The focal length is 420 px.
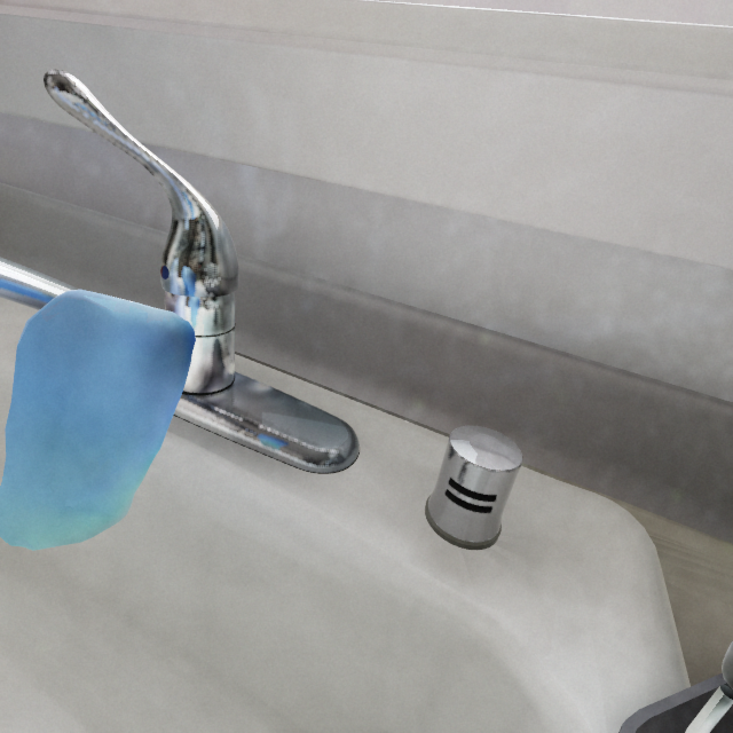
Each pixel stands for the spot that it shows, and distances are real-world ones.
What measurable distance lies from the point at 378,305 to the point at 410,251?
0.051 m

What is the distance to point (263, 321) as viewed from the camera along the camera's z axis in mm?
408

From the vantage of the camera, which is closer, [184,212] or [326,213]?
[184,212]

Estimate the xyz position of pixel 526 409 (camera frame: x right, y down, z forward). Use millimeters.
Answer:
(125, 34, 331)

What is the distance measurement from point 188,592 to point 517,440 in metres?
0.261

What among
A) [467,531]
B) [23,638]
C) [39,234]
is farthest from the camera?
[39,234]

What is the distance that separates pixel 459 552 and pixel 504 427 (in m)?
0.140

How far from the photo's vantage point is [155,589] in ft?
0.956

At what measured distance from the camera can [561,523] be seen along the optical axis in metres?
0.258

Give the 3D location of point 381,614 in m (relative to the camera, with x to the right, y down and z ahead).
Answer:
(0.008, 0.126, 0.215)

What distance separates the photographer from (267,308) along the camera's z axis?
15.78 inches

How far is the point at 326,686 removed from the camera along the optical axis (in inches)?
9.69

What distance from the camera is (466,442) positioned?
0.739ft

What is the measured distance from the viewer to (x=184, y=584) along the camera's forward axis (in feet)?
0.907

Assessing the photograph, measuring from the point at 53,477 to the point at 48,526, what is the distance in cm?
2.5

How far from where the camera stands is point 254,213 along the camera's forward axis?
38.9cm
